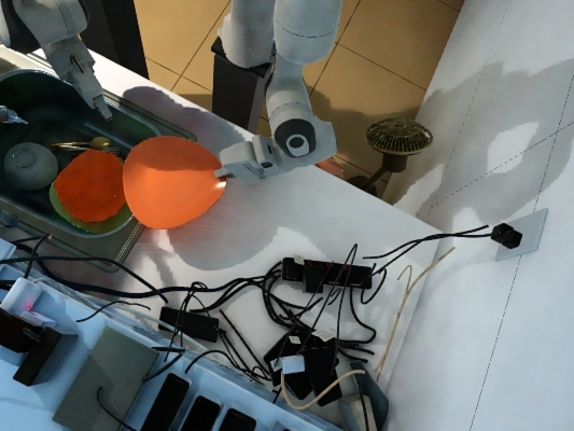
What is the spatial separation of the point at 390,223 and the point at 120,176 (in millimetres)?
768

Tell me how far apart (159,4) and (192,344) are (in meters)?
1.883

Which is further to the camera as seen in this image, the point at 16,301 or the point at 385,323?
the point at 385,323

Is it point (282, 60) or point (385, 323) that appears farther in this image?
point (385, 323)

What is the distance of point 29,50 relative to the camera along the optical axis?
2.926 ft

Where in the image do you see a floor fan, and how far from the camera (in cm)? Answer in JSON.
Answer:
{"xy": [404, 144], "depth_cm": 170.8}

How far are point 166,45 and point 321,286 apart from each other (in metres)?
1.673

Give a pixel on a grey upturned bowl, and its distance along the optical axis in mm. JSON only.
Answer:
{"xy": [24, 172], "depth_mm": 1219}

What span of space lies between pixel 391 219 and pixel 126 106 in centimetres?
77.5

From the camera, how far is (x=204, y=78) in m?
2.236

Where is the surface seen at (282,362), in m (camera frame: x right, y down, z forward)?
(-0.009, 0.315, 0.975)

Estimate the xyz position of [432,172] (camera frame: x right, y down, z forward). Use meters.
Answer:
(0.526, -0.154, 1.643)

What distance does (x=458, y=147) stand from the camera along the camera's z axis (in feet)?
4.952

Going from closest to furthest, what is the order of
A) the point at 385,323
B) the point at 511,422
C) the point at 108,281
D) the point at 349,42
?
the point at 511,422, the point at 108,281, the point at 385,323, the point at 349,42

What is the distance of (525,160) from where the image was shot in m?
1.026

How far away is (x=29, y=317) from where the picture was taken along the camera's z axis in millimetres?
757

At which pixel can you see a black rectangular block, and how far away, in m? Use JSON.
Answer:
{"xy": [167, 397], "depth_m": 0.721}

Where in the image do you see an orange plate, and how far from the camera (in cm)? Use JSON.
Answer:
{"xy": [157, 194], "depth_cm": 107.8}

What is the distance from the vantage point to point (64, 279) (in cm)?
106.7

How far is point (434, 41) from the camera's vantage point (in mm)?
2548

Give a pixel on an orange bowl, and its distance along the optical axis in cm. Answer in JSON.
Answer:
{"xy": [93, 191], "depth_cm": 128.5}

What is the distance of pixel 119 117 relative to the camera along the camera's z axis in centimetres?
124.6
